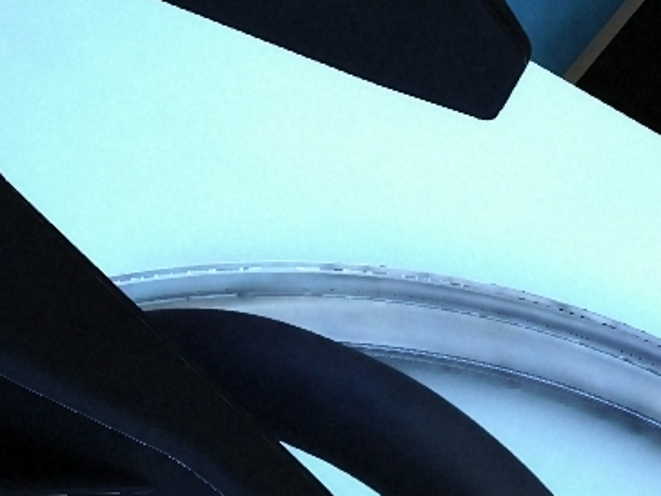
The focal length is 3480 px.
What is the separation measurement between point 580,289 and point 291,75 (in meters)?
0.06

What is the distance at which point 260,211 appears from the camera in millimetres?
475

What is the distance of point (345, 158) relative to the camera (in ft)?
1.59

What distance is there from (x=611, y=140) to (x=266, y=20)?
0.438 ft

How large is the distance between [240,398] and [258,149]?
14.3cm

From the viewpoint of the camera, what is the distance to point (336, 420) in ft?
1.12

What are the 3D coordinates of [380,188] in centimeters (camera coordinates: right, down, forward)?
(0.7, -0.8, 48.0)

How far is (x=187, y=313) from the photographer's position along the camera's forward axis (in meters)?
0.35

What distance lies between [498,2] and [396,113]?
0.447ft

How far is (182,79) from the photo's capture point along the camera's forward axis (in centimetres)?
49.7

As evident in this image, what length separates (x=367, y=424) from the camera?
0.34 metres

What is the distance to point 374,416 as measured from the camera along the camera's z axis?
1.116 feet

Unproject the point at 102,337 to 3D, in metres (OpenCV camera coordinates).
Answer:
(-0.019, 0.007, 0.286)

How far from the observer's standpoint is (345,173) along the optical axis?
482mm

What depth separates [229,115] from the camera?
1.610 ft

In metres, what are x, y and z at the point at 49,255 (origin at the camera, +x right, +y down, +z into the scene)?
(-0.023, 0.001, 0.282)

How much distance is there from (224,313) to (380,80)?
33 mm
